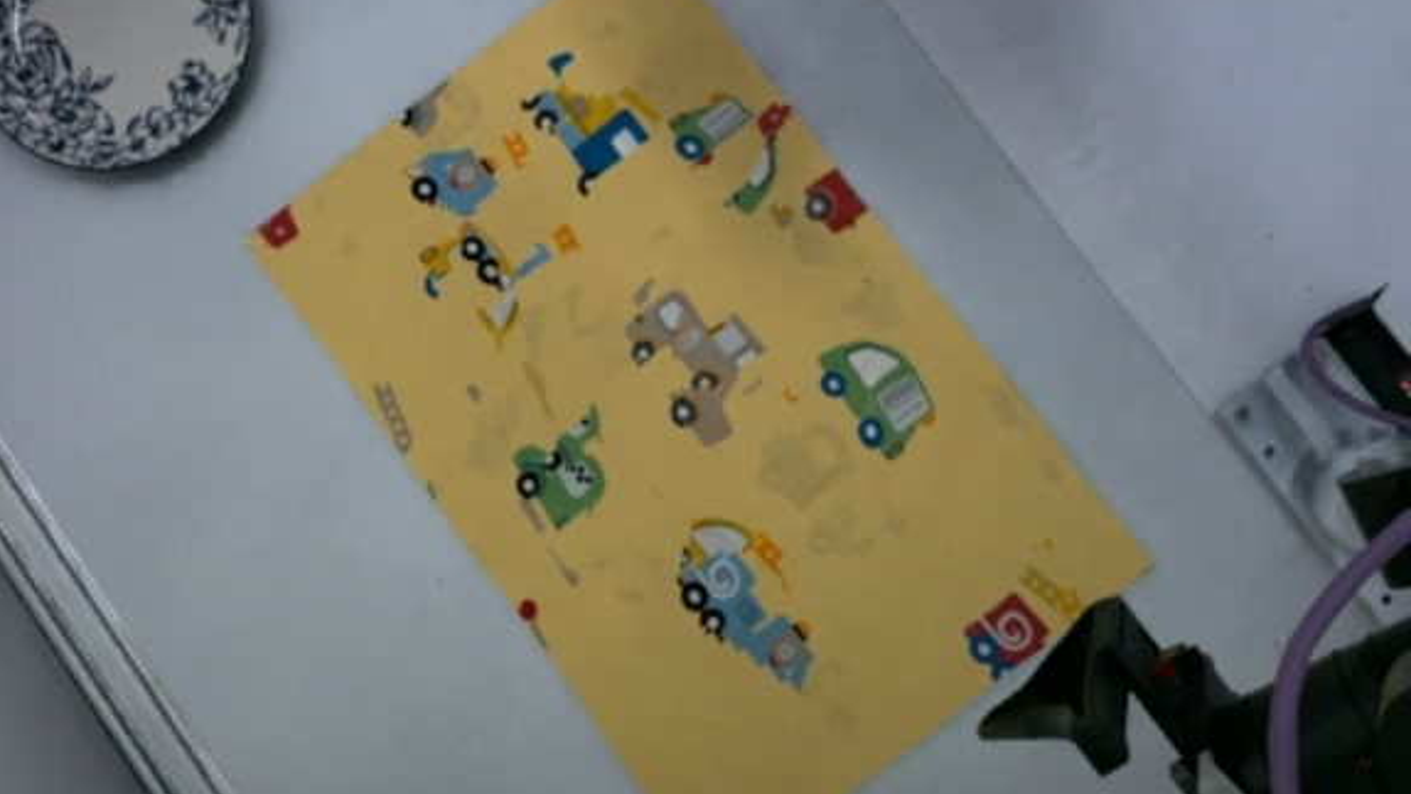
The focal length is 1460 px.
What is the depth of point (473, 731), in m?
1.013
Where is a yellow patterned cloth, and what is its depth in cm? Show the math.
Position in the image: (696, 566)
Edges: (446, 79), (934, 729)
Size in the image = √((934 - 446)² + (729 - 79)²) = 813 px
Actual size ≈ 56.5 cm
Depth = focal length · actual size / size in the image = 1460 · 56.5 / 813 = 101.5 cm
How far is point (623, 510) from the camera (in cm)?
100.9
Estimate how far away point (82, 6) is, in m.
1.070
